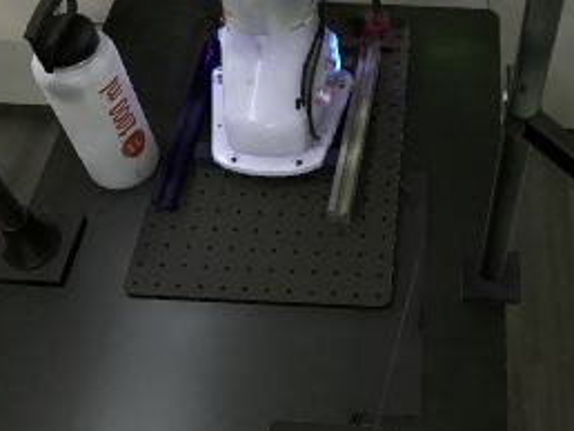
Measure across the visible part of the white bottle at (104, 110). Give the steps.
Real size: about 8.8 cm
Opposite edges: (63, 128), (137, 97)
Size in the image = sqrt((137 - 63)^2 + (128 - 97)^2) = 80 px
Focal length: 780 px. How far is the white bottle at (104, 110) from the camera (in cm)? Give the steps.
Distance from the camera = focal length * real size / size in the image = 780 * 8.8 / 80 = 85.8 cm
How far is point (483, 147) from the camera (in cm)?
102.2
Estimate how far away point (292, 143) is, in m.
0.942
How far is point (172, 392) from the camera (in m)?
0.826
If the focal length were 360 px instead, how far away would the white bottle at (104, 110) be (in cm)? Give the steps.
Distance from the camera = focal length * real size / size in the image = 360 * 8.8 / 80 = 39.6 cm
